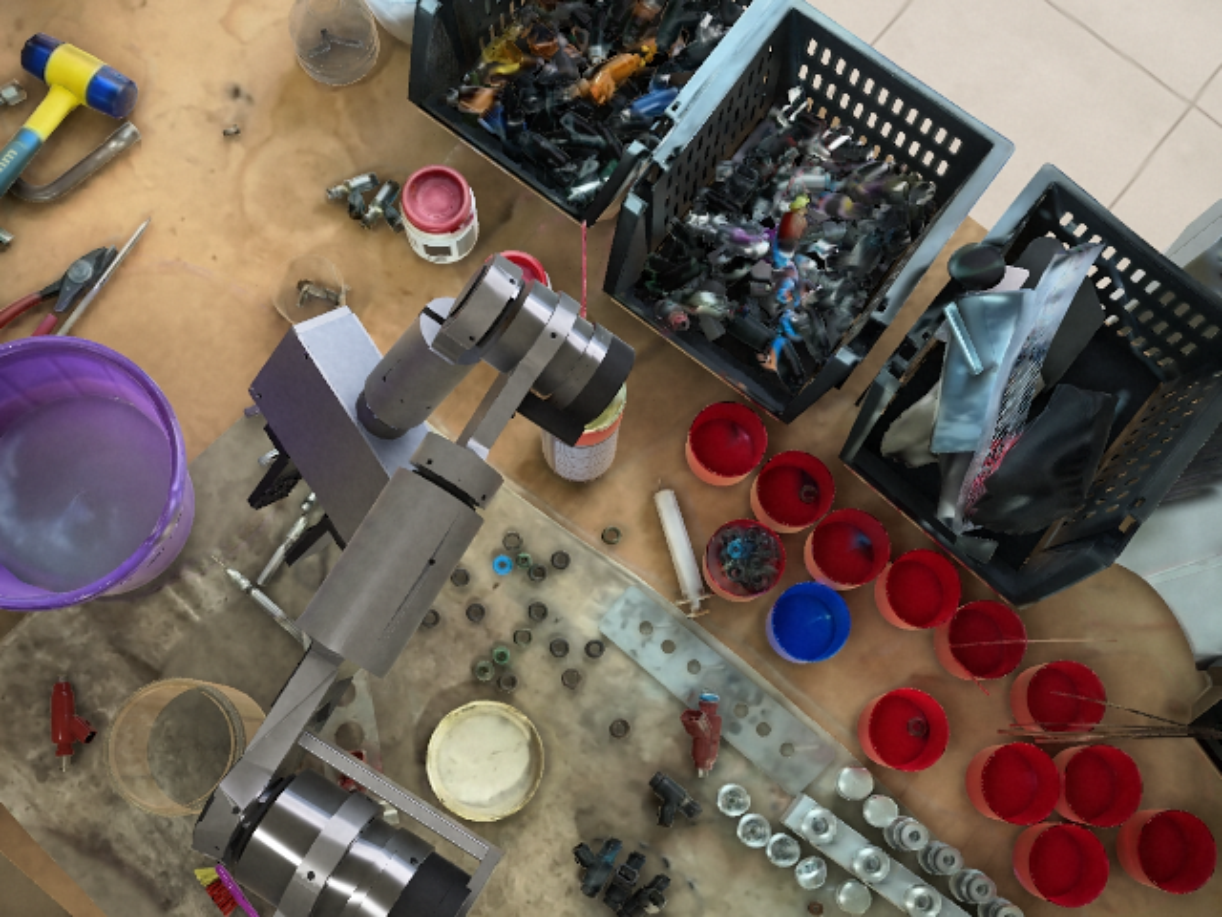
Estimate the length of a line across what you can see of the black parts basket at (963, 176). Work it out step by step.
Physical size ≈ 24.6 cm
Opposite edges: (688, 355), (898, 65)
Size in the image = √((898 - 688)² + (355 - 65)²) = 358 px
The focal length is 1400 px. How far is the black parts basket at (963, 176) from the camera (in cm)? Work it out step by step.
Distance from the camera = focal length × physical size / size in the image = 1400 × 24.6 / 358 = 96.2 cm
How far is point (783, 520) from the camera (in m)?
1.026
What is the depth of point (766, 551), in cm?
98.7
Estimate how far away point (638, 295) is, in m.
1.019
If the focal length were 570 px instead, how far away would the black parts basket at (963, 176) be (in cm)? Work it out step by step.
Distance from the camera = focal length × physical size / size in the image = 570 × 24.6 / 358 = 39.2 cm
